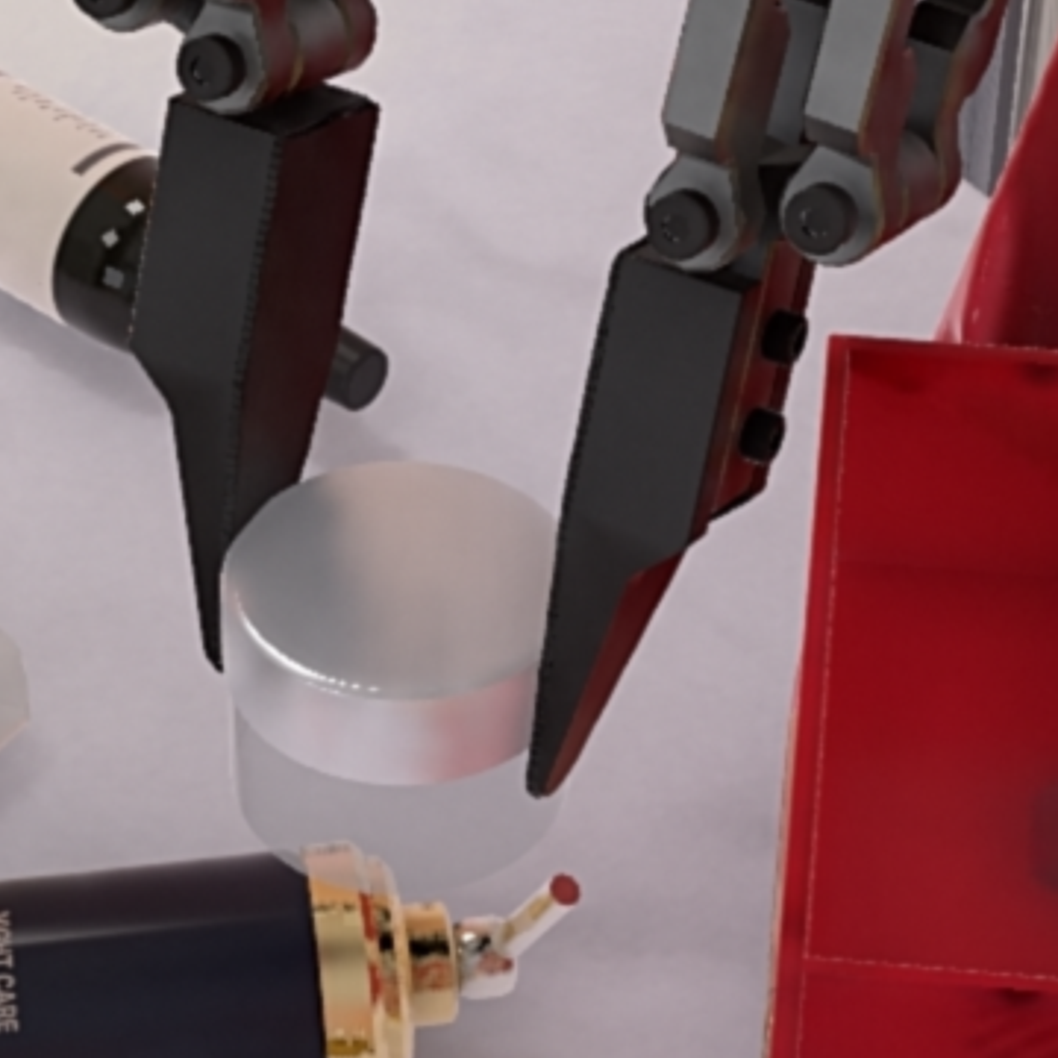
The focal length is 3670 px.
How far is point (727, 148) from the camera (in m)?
0.323
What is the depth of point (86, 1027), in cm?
57.2
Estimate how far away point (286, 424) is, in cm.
36.8
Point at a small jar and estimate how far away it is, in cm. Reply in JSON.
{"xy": [495, 824], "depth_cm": 36.3}
